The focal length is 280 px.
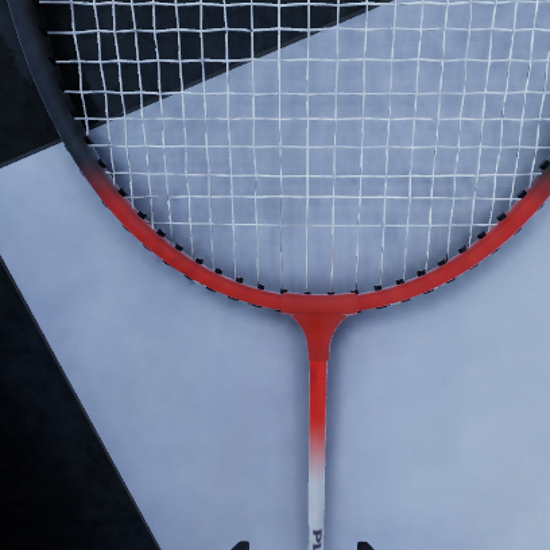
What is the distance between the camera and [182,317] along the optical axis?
0.121m

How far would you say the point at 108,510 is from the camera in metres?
0.126

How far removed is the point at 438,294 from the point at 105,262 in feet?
0.444

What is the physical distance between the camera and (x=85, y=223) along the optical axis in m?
0.127

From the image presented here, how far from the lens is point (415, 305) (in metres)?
0.105

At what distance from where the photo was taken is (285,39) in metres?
0.116

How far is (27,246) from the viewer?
0.131m

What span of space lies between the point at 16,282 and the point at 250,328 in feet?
0.319

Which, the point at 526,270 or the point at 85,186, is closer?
the point at 526,270

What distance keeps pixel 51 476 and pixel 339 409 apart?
14.0cm

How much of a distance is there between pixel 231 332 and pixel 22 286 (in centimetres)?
8.7

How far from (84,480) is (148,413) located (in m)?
0.050

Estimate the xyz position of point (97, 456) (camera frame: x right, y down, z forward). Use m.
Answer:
(-0.080, 0.088, 0.127)

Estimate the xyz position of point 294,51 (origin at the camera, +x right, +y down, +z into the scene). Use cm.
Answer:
(1.0, -7.3, 11.5)

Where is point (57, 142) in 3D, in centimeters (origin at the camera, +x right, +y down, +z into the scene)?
(-7.8, -4.4, 12.9)

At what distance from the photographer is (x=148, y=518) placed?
0.402 ft

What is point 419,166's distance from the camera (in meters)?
0.107

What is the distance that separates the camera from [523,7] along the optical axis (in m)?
0.103

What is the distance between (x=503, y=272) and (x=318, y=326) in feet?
0.253
